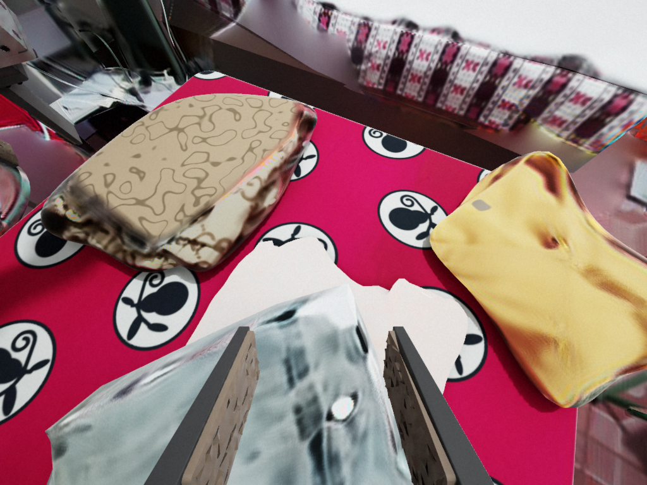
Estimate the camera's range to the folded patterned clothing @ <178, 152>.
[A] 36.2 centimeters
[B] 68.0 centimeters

[A]

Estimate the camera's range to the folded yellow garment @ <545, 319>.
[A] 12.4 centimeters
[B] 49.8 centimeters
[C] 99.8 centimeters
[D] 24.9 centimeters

[D]

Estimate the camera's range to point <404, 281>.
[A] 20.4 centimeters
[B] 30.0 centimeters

[B]

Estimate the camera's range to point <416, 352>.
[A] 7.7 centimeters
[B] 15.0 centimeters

[A]

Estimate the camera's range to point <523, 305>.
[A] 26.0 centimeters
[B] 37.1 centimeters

[A]

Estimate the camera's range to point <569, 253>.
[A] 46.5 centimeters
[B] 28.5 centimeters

[B]

